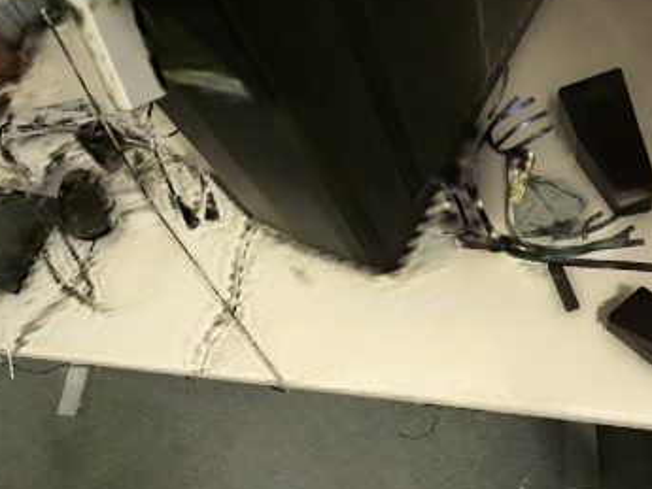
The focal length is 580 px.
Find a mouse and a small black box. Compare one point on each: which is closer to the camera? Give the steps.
Mouse: pixel (82, 189), depth ≈ 78.9 cm
Small black box: pixel (584, 110), depth ≈ 60.0 cm
Depths: 60.0 < 78.9
Closer to the camera: small black box
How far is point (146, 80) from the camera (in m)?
0.385
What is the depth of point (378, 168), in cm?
53.5
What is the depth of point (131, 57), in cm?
37.1
